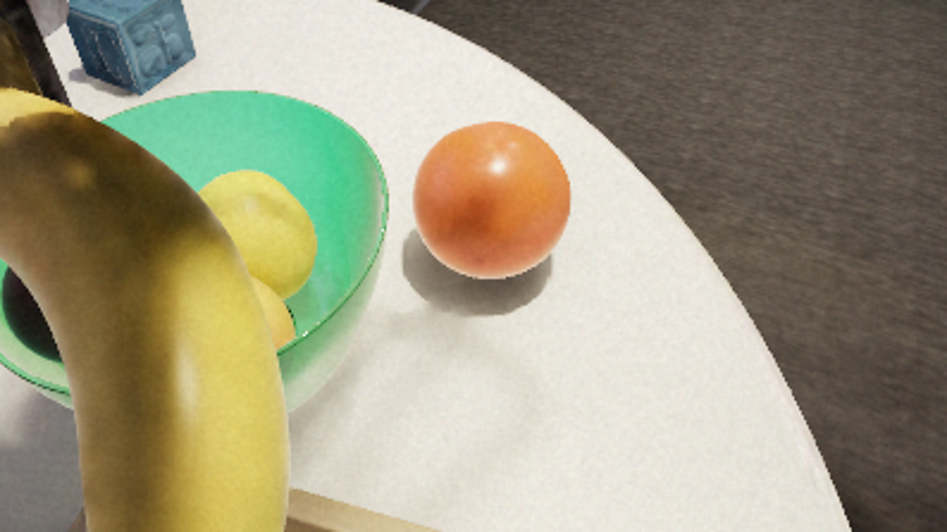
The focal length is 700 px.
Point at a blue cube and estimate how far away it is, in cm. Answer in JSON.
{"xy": [132, 44], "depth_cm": 44.0}
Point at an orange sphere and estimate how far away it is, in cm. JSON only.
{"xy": [490, 184], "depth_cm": 28.9}
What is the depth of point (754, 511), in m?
0.25
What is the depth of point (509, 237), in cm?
29.1
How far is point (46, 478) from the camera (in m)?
0.27
